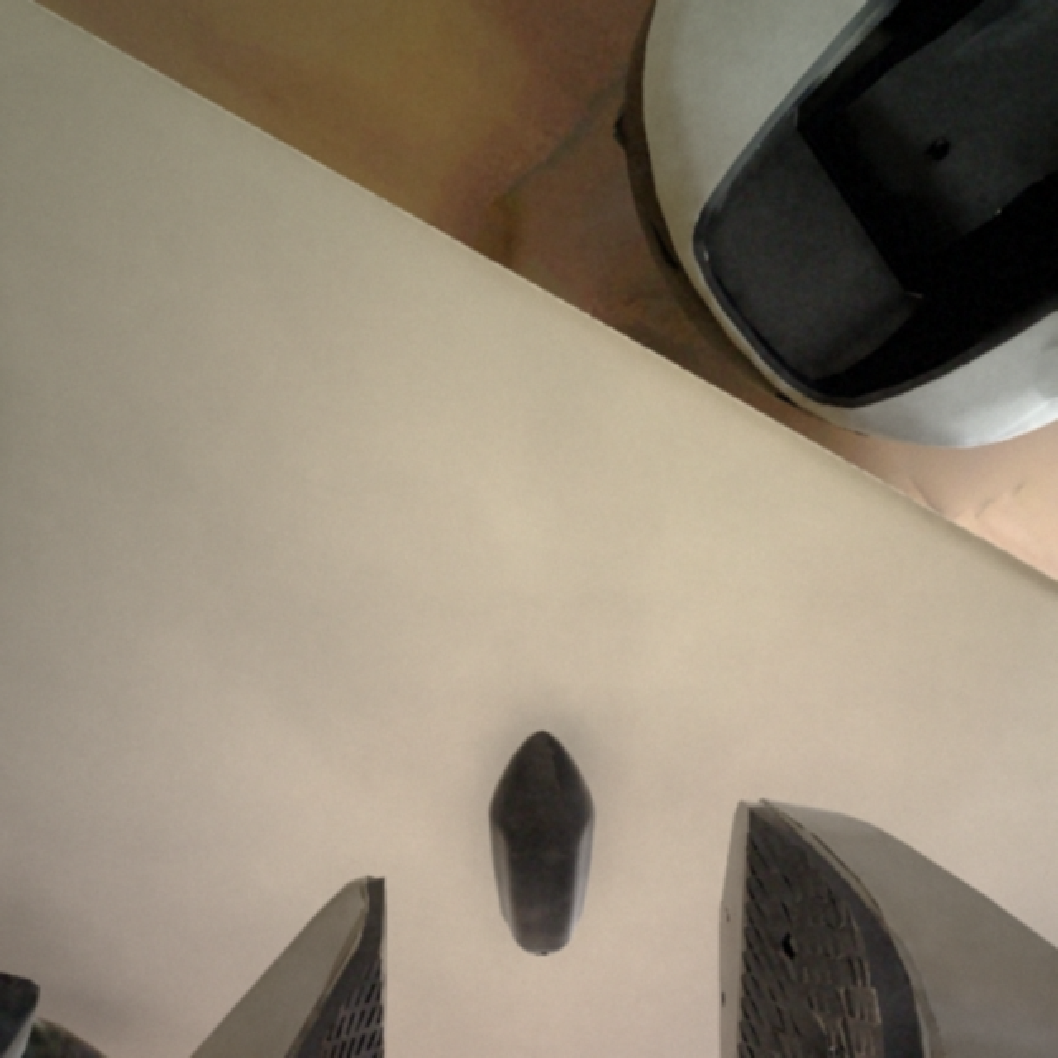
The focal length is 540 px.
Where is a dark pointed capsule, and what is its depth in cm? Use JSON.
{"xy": [533, 878], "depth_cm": 9.3}
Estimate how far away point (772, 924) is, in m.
0.058
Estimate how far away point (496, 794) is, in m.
0.095
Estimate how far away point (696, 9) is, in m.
0.424
